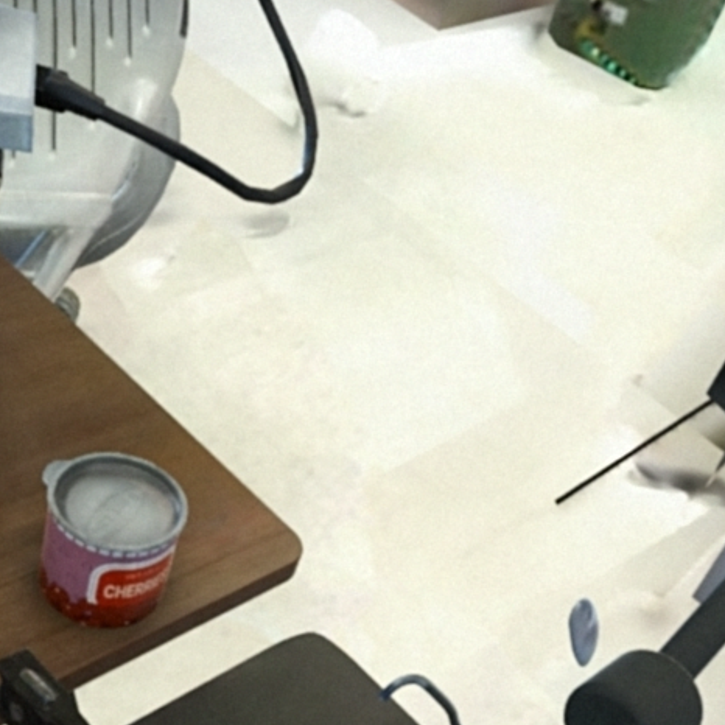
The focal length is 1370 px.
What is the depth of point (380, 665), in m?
1.652
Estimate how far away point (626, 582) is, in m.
1.863
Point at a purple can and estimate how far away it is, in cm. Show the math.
Pixel: (69, 588)
Edges: (40, 559), (164, 588)
Span in the image = √((164 - 40)² + (588 - 559)²) = 127 px
Real span ≈ 6.0 cm
Depth = focal length · real span / span in the image = 1370 · 6.0 / 127 = 64.7 cm
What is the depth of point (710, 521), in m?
2.002
